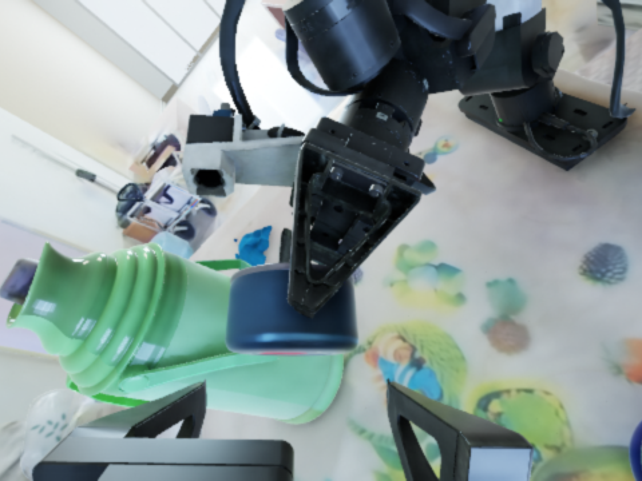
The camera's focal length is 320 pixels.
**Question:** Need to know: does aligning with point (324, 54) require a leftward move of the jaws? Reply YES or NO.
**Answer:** NO

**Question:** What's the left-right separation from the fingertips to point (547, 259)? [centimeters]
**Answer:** right: 28.0 cm

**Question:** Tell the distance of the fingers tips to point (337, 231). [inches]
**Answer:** about 4.5 in

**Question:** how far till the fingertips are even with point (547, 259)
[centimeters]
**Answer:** about 19.7 cm

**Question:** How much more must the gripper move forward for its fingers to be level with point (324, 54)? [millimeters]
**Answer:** about 62 mm

